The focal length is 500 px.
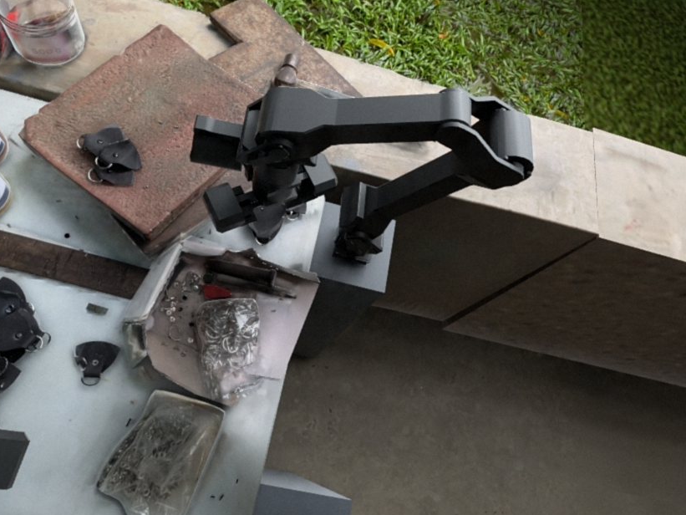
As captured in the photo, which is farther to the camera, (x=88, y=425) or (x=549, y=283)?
(x=549, y=283)

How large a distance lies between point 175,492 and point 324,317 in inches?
18.78

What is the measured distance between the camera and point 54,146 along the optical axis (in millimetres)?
751

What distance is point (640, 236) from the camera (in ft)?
3.242

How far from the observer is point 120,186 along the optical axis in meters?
0.750

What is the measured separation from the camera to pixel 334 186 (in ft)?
2.389

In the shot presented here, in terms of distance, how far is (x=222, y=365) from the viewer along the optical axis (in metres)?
0.737

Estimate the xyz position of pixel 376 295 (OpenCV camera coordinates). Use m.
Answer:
(0.059, 0.066, 0.877)

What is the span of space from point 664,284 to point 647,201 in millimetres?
205

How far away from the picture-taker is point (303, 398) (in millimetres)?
1489

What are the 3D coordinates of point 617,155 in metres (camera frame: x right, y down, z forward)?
(0.593, -0.219, 1.057)

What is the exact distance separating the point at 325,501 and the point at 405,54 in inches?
78.68

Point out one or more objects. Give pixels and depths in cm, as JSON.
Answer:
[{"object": "black leather fob", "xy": [102, 357], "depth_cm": 72.1}, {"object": "open tray box", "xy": [161, 272], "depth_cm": 73.4}]

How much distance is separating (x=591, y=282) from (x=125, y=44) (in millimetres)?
1098

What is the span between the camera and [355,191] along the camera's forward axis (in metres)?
0.721

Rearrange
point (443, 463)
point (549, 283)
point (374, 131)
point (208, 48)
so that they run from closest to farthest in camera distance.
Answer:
point (374, 131) < point (208, 48) < point (549, 283) < point (443, 463)

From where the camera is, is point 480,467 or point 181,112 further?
point 480,467

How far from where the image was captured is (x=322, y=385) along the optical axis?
4.969 ft
